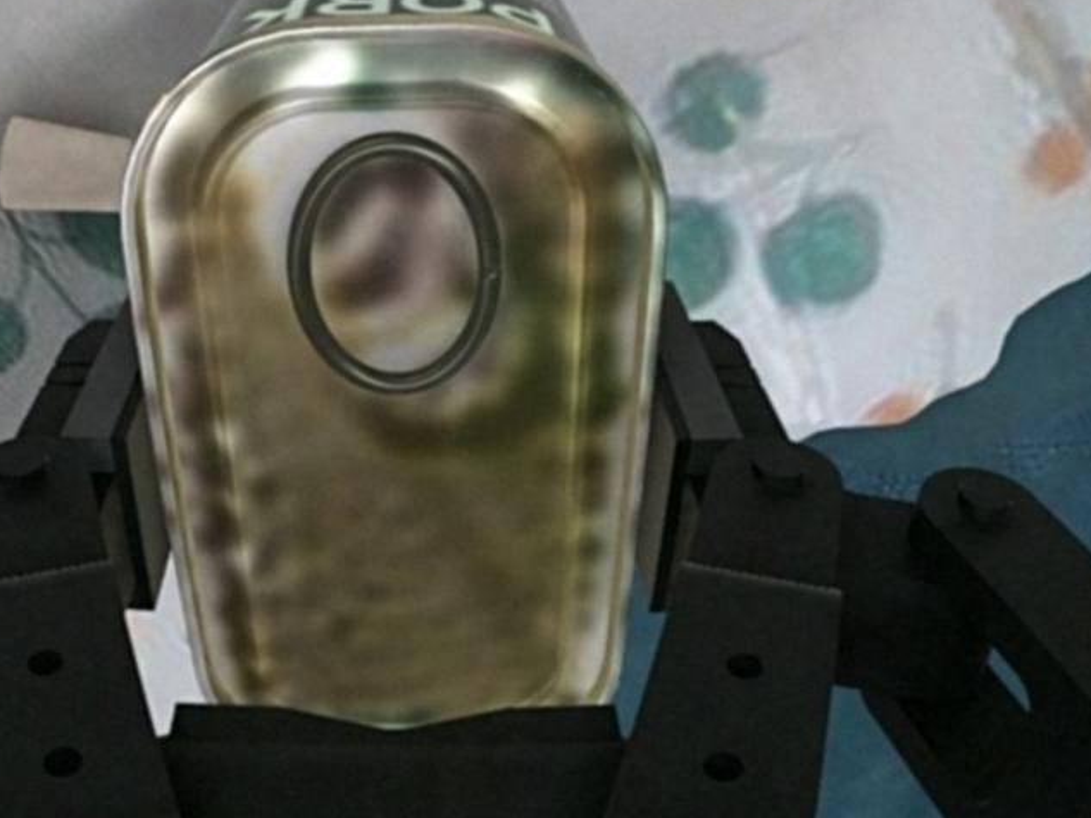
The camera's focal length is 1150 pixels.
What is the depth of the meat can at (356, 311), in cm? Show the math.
Physical size: about 5.1 cm
Edges: (136, 338), (664, 275)
Size in the image = sqrt((664 - 136)^2 + (338 - 275)^2) = 532 px
Distance from the camera = focal length * physical size / size in the image = 1150 * 5.1 / 532 = 11.0 cm
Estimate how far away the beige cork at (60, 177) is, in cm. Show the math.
Physical size: about 1.8 cm
Edges: (54, 209), (70, 127)
Size in the image = sqrt((70 - 54)^2 + (209 - 127)^2) = 84 px
Distance from the camera = focal length * physical size / size in the image = 1150 * 1.8 / 84 = 24.6 cm
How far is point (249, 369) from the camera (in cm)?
11.4
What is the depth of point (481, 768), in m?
0.069
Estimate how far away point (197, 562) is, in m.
0.125
